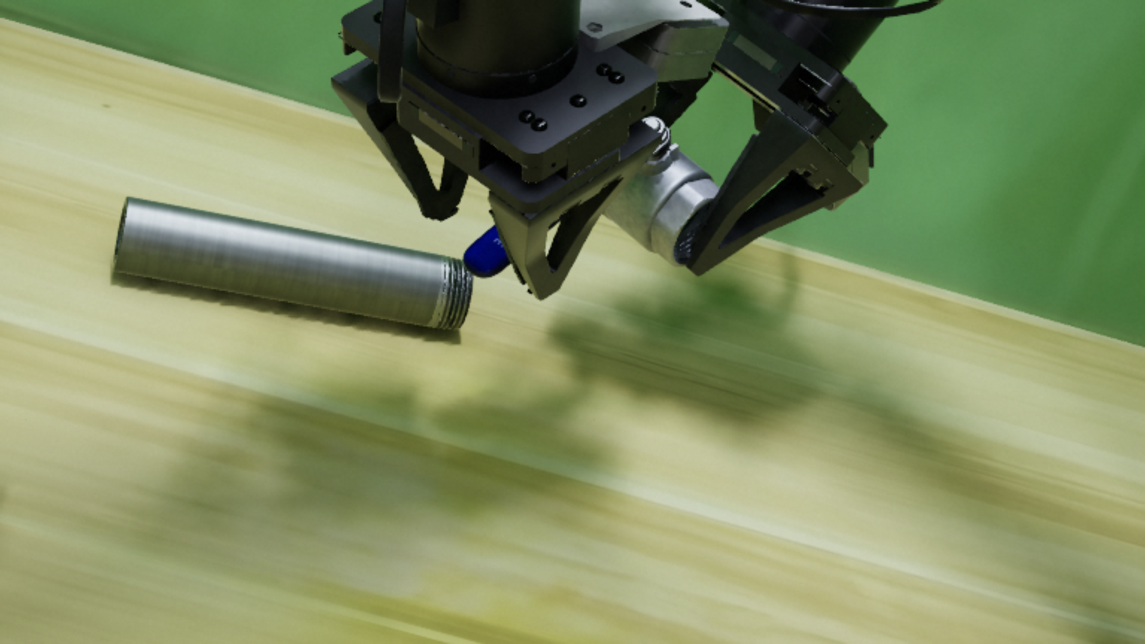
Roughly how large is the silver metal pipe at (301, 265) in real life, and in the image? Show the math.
True size ≈ 15.1 cm
Endpoints: (117, 233), (471, 295)
Size in pixels = √((471 - 117)² + (295 - 233)²) = 359 px
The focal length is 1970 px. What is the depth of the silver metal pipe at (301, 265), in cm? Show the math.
Distance from the camera = focal length × true size / size in pixels = 1970 × 15.1 / 359 = 82.9 cm
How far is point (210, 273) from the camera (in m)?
0.821
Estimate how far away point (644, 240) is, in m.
0.835
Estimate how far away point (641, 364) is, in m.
0.894
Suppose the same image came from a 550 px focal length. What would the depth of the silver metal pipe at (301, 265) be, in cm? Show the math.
Distance from the camera = focal length × true size / size in pixels = 550 × 15.1 / 359 = 23.1 cm
